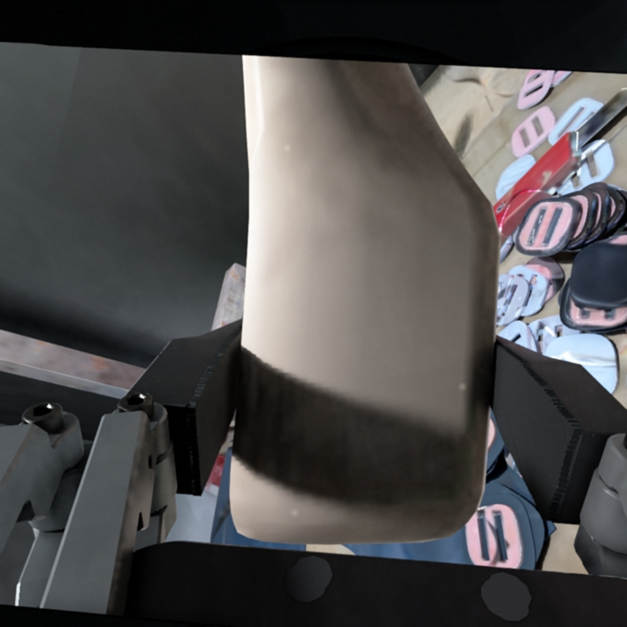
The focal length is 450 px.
Input: Need the farther of the black rimmed pink buckle located at (583,234) and the red utility knife located at (559,165) from the camera. Use a full sentence.
Output: When the black rimmed pink buckle located at (583,234) and the red utility knife located at (559,165) are compared by camera distance, the farther is the red utility knife.
Input: Need to know how much deeper the surface at (593,253) is than the surface at (204,49). [cm] Use a full sentence.
Output: The depth offset of the surface at (593,253) relative to the surface at (204,49) is 27 cm.
Input: Is the surface at (164,485) farther from the camera than the surface at (338,294), or is it the other way around? Use a full sentence.
Output: Comparing the surface at (338,294) and the surface at (164,485), the more distant object is the surface at (338,294).
